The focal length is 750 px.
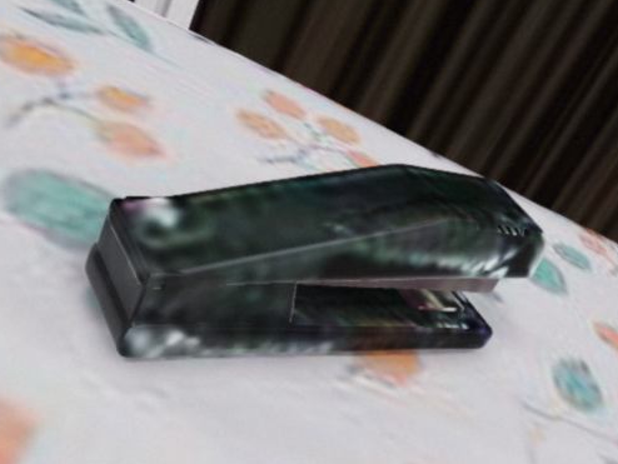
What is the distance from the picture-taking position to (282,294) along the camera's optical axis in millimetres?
179

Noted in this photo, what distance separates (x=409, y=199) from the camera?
193 mm

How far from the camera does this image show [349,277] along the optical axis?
185 mm

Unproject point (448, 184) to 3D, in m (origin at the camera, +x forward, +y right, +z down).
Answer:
(0.209, 0.039, -0.013)

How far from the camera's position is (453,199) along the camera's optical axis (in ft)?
0.660

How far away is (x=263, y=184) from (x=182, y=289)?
0.127 feet

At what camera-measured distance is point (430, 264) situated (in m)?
0.196

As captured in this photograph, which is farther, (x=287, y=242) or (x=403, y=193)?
(x=403, y=193)

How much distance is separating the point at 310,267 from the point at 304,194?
2.1cm

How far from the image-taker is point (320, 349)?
19.7 cm

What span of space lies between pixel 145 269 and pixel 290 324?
0.138 ft

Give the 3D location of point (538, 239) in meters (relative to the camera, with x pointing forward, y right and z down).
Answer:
(0.211, 0.066, 0.002)

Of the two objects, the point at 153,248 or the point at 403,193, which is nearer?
the point at 153,248

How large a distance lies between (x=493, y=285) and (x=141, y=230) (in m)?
0.114

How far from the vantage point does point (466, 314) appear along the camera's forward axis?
231 millimetres

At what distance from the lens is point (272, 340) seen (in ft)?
0.608
